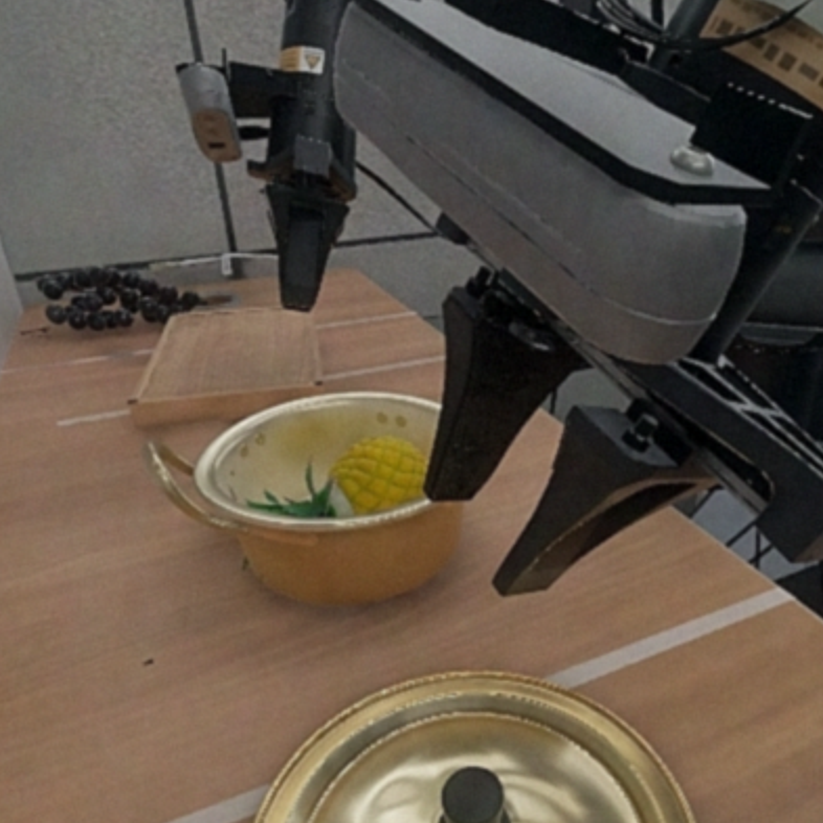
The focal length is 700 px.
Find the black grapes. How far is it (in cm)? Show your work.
Position in the image: (158, 300)
Edge pixels: (115, 268), (121, 326)
Size in pixels = √((121 − 115)² + (326 − 268)²) = 58 px
Actual size ≈ 6.6 cm
Distance from the camera = focal length × actual size / size in pixels = 700 × 6.6 / 58 = 79.7 cm
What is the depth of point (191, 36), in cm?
88.1
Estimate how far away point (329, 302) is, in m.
0.919
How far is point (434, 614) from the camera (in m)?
0.385
